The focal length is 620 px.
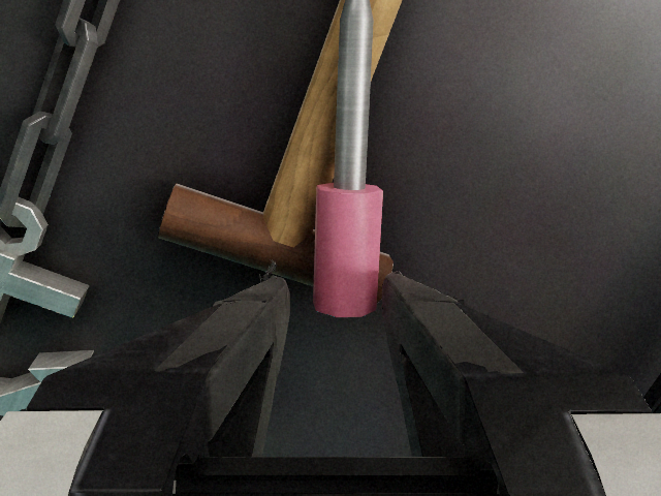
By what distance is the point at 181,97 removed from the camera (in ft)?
0.546

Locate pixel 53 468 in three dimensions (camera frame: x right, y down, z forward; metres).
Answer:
(-0.034, 0.027, 0.075)

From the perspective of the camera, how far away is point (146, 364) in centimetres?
9.5

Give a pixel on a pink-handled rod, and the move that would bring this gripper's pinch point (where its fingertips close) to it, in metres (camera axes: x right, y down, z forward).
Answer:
(351,196), offset (0.004, -0.021, -0.014)

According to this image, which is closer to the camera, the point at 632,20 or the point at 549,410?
the point at 549,410

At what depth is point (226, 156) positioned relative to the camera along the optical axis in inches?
6.81

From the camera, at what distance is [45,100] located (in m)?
0.159

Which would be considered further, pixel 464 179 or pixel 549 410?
pixel 464 179

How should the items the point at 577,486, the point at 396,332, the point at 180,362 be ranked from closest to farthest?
1. the point at 577,486
2. the point at 180,362
3. the point at 396,332

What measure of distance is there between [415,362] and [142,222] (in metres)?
0.093

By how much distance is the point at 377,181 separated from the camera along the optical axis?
0.180 metres

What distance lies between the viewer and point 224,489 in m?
0.087

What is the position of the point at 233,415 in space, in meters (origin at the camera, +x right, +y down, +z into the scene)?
(-0.020, 0.035, 0.131)

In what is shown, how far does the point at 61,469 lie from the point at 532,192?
15.1cm

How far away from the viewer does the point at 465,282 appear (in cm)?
19.4

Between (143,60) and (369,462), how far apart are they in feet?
0.400

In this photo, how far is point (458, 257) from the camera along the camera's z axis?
0.626ft

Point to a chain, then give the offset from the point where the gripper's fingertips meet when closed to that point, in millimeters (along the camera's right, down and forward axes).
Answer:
(79, 55), offset (-62, -56, -13)

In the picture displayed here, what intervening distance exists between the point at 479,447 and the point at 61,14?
134mm
